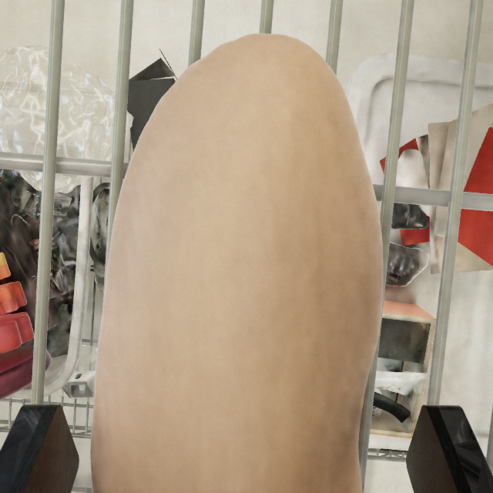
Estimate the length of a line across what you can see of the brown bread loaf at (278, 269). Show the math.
Actual span ≈ 5.7 cm
Endpoints: (108, 258), (382, 276)
Span in the image = sqrt((382 - 108)^2 + (276 - 258)^2) = 275 px
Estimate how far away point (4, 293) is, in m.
0.54
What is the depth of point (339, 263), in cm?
9.3
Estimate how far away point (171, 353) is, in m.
0.09
